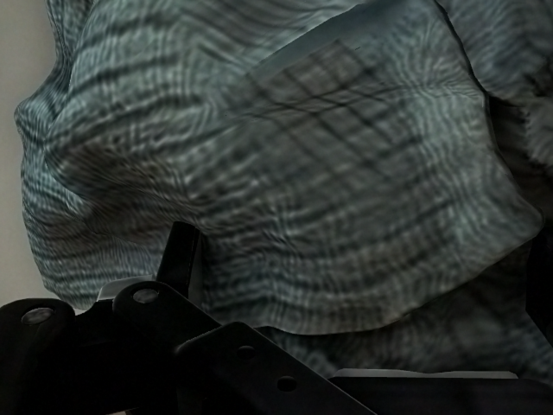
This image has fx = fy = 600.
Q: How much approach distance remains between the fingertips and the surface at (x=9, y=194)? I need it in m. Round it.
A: Looks like 0.06 m.
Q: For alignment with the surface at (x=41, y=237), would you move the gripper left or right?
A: Left, that's it.
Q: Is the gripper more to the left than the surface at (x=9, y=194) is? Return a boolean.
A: False
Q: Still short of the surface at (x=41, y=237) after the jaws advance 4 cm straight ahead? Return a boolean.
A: False
